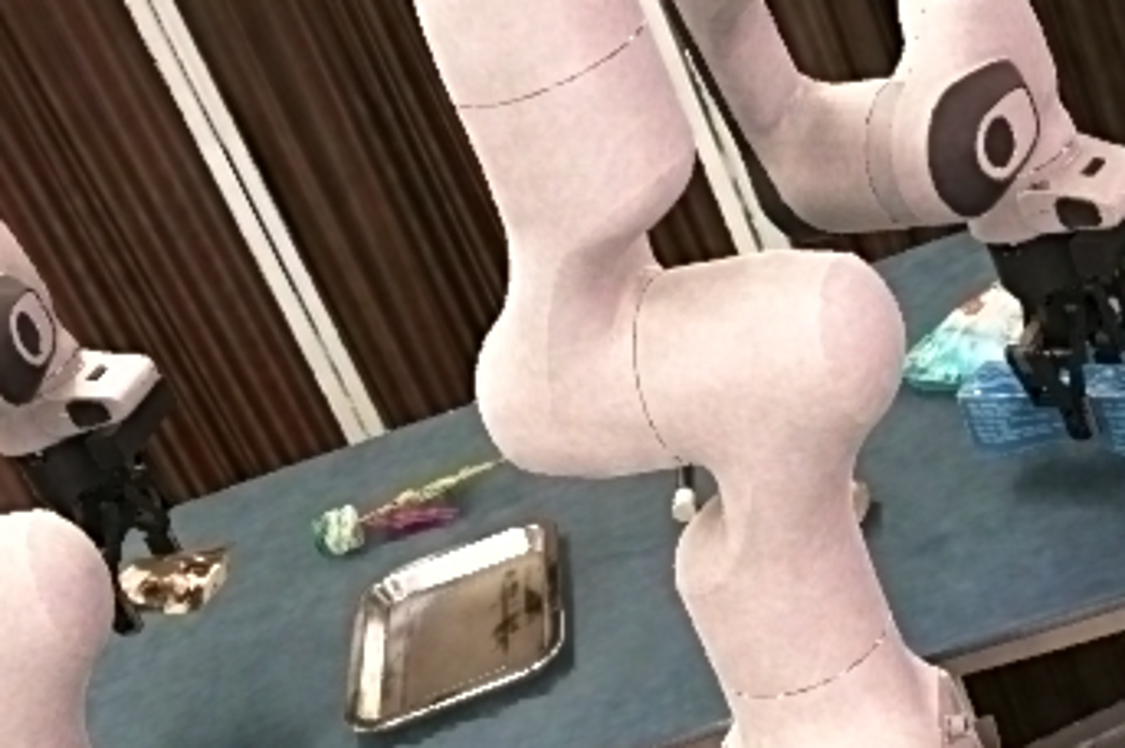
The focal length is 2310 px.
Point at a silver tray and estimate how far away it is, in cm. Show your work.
Pixel: (434, 608)
Edge pixels: (351, 665), (560, 587)
Span in pixels = sqrt((560 - 351)^2 + (665 - 587)^2) = 223 px
True span: about 17.9 cm
Depth = focal length * true span / span in pixels = 2310 * 17.9 / 223 = 185.4 cm
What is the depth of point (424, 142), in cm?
225.3
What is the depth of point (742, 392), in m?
1.218
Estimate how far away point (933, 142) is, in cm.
141.7
